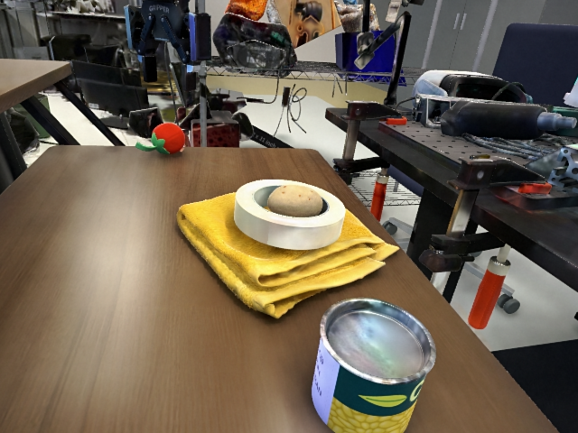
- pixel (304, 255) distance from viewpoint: 36.0 cm.
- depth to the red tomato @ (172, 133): 59.7 cm.
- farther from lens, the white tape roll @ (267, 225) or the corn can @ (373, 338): The white tape roll.
